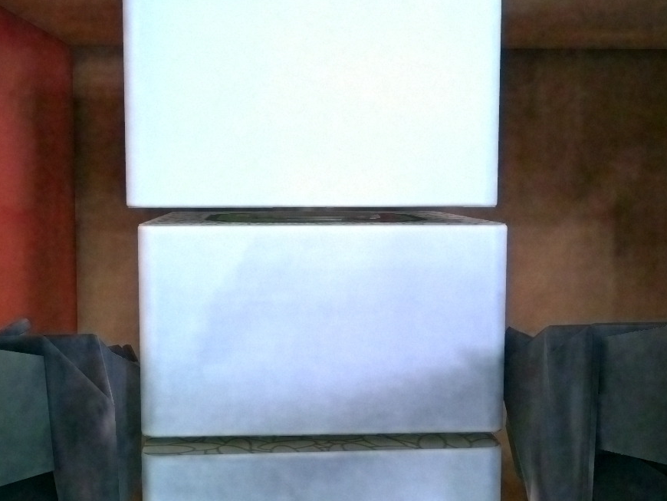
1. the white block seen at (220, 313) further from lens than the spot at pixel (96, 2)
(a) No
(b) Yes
a
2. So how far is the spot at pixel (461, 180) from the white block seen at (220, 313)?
27 mm
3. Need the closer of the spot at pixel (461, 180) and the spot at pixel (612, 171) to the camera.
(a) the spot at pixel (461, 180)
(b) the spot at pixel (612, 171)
a
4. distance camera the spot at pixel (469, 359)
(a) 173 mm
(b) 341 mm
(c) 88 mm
c
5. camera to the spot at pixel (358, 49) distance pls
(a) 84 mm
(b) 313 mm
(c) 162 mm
a
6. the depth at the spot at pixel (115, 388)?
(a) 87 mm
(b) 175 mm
a
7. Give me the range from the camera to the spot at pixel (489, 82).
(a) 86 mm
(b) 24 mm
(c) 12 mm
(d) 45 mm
a
